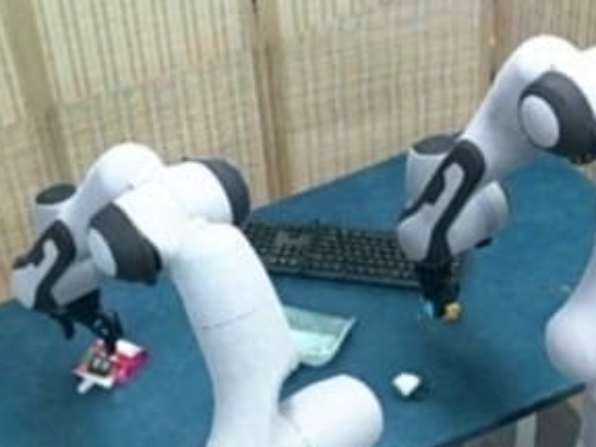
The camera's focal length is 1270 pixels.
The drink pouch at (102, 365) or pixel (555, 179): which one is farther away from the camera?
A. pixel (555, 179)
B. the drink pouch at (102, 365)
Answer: A. pixel (555, 179)
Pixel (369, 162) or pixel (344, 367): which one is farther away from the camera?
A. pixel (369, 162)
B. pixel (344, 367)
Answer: A. pixel (369, 162)
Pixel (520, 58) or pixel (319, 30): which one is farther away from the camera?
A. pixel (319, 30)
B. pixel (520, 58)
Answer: A. pixel (319, 30)
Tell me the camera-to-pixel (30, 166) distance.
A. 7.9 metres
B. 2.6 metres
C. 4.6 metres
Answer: B. 2.6 metres
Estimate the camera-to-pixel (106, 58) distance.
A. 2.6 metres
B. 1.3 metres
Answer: A. 2.6 metres
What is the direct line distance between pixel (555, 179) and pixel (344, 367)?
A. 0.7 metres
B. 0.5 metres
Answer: A. 0.7 metres
